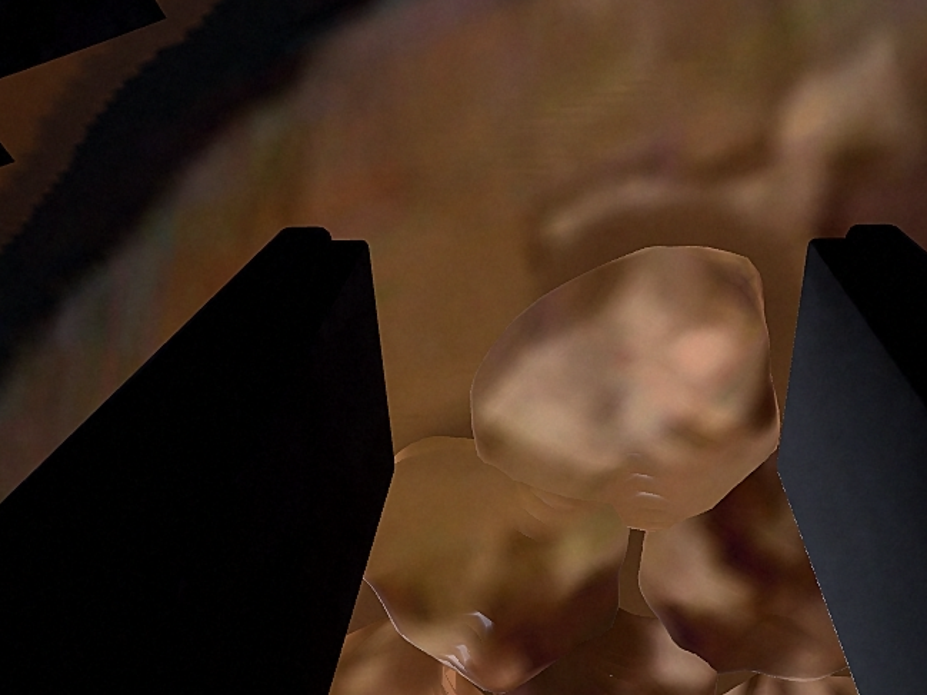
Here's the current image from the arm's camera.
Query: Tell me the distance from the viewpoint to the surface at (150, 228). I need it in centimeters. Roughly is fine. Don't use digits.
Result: Nine centimetres.
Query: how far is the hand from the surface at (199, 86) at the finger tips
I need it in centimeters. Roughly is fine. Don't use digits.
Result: Five centimetres.
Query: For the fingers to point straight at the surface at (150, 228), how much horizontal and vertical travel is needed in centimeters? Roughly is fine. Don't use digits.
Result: Left four centimetres; up one centimetre.
